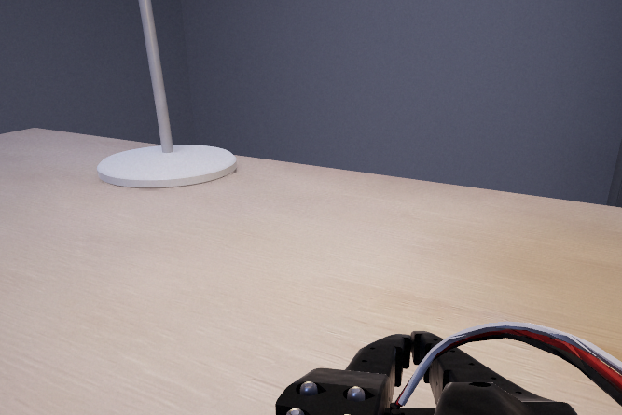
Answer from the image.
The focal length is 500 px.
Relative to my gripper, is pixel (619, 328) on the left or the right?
Right.

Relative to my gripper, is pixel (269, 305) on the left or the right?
Left.

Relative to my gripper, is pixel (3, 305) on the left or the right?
Left.

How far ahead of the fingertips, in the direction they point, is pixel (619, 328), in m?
0.103 meters.

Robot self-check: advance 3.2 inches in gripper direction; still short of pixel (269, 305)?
Yes.

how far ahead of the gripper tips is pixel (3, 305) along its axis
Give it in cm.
12.2 centimeters.

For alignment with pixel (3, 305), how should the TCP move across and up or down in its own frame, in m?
0.219 meters left and 0.037 meters down.

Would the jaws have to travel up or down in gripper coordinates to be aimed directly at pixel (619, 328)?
Down.

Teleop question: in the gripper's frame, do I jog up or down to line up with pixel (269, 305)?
Down.

